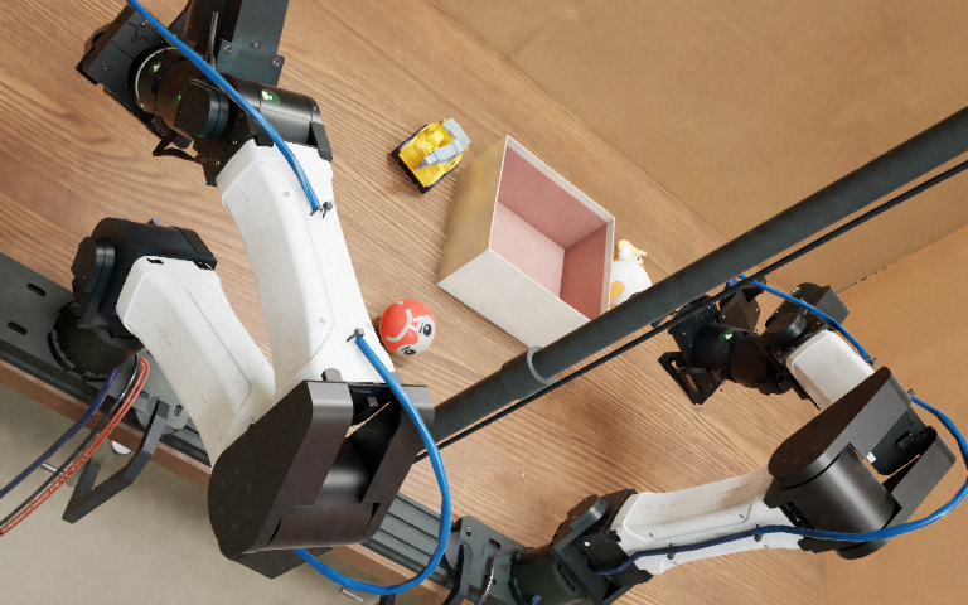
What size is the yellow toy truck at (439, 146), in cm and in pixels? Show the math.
Physical span: about 8.6 cm
Opposite edges: (406, 173), (462, 129)
Apparent span = sqrt((462 - 406)^2 + (173 - 129)^2) = 71 px
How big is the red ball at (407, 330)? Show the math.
Physical span: about 6.0 cm
Opposite edges: (407, 299), (407, 356)
Apparent span = 356 - 299 = 57 px
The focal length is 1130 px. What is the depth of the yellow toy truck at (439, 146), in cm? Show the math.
Depth = focal length * physical span / apparent span = 1130 * 8.6 / 71 = 136.9 cm
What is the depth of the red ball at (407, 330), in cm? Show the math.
Depth = focal length * physical span / apparent span = 1130 * 6.0 / 57 = 118.9 cm
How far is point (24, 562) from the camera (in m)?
1.612
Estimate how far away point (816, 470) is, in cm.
85.6
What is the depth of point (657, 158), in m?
1.707
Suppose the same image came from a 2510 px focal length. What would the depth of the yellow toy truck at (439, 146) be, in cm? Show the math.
Depth = focal length * physical span / apparent span = 2510 * 8.6 / 71 = 304.0 cm
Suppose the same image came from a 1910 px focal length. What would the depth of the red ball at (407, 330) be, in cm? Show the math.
Depth = focal length * physical span / apparent span = 1910 * 6.0 / 57 = 201.1 cm
